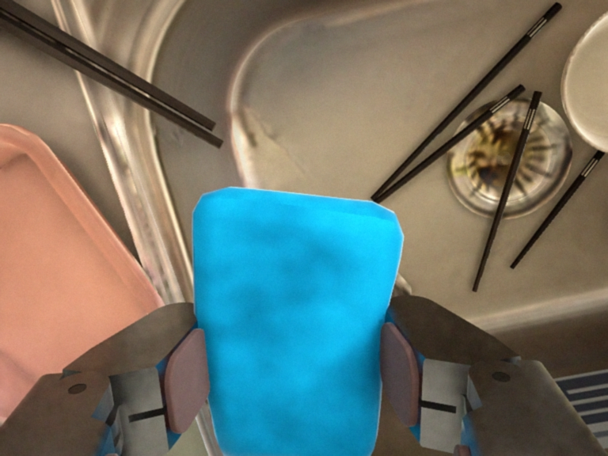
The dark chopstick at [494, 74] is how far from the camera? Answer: 423 mm
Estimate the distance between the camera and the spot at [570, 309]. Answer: 479 mm
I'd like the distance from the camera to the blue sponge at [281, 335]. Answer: 176 mm
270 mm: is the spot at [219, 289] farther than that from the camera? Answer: No
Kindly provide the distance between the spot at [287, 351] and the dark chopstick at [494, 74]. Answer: 355 mm
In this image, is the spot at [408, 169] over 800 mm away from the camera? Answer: No
